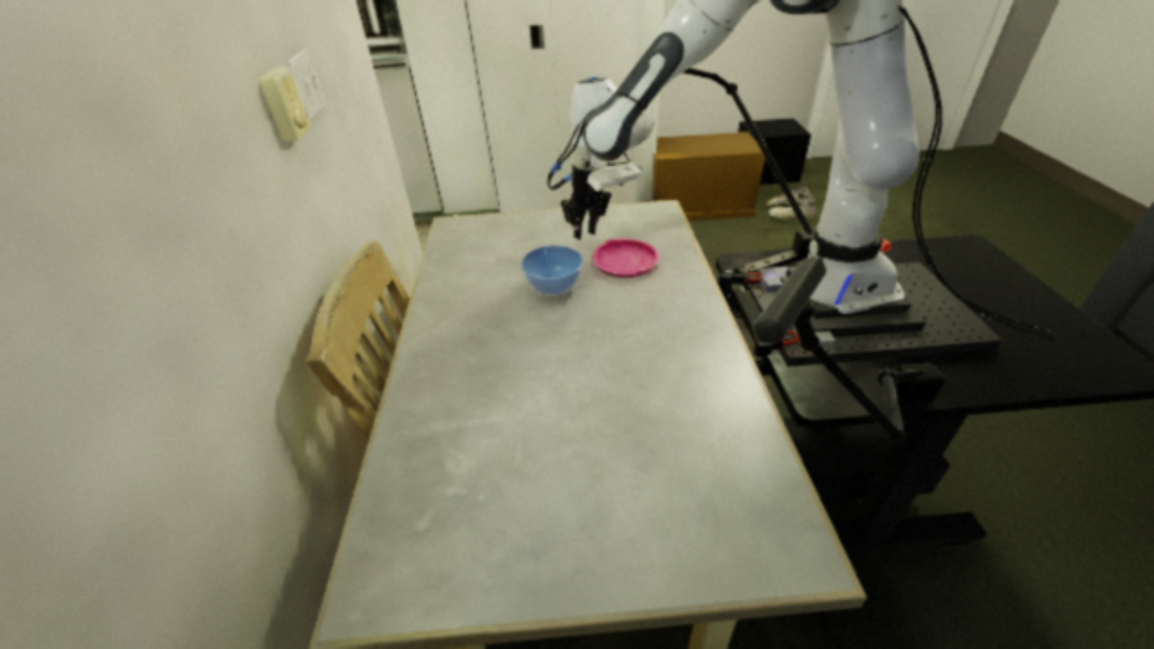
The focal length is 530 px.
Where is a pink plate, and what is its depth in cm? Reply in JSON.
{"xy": [644, 255], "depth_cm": 141.6}
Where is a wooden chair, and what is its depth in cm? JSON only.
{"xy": [339, 325], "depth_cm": 105.9}
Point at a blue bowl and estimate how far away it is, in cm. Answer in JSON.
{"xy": [541, 273], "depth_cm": 134.5}
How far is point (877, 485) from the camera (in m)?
1.361
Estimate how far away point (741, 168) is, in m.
2.910
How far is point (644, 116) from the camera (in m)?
1.078
